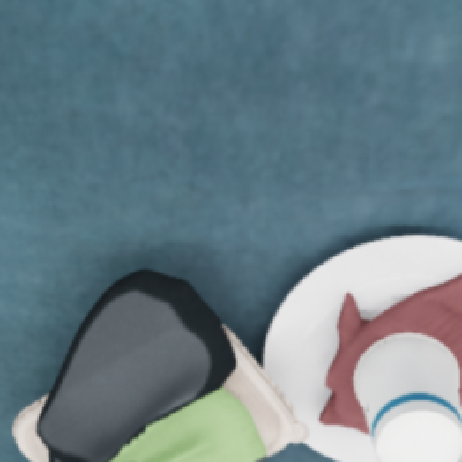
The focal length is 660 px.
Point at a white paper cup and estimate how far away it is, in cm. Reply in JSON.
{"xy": [429, 411], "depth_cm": 36.2}
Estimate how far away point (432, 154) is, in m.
0.409
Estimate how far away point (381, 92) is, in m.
0.390
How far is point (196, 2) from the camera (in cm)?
36.4
